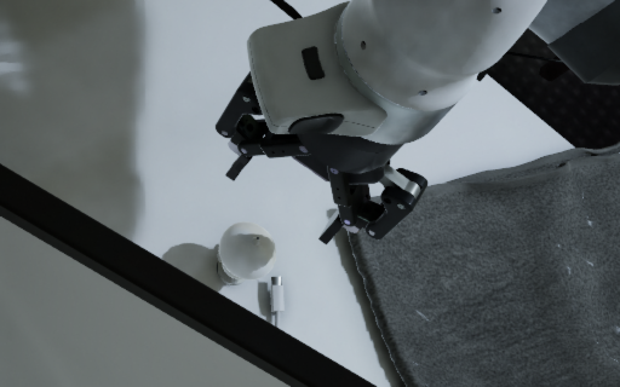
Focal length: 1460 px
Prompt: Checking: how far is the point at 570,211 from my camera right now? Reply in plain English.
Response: Its depth is about 123.4 cm.

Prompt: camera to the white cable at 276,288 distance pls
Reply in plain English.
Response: 111.7 cm or so.

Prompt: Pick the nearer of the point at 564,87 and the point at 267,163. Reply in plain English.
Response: Should be the point at 267,163.

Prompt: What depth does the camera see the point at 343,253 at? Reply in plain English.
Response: The depth is 116.4 cm.

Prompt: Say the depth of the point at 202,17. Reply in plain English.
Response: The point at 202,17 sits about 120.4 cm away.

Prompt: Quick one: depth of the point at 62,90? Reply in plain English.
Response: Looks like 113.5 cm.

